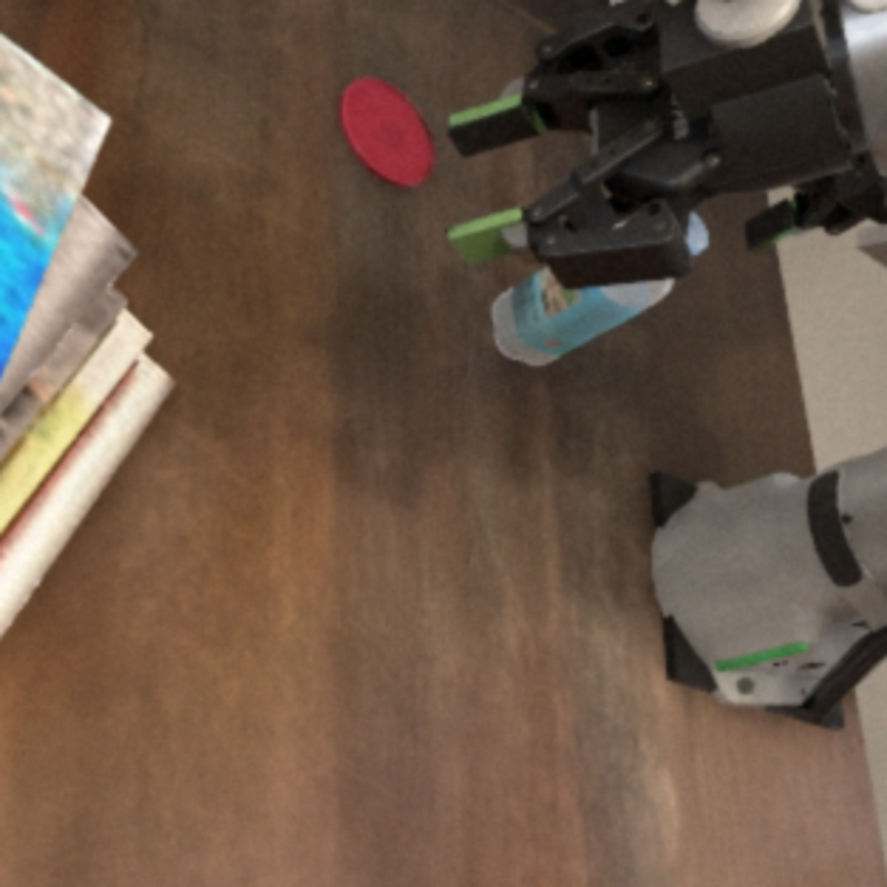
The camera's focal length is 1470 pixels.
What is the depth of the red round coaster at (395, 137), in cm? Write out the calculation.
Actual size ≈ 9.1 cm
Opposite edges: (345, 90), (430, 175)
Size in pixels = √((430 - 345)² + (175 - 90)²) = 120 px
Distance = focal length · actual size / size in pixels = 1470 · 9.1 / 120 = 111.5 cm
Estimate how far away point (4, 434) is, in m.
0.750
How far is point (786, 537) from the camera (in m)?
1.052
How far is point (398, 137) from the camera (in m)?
1.121
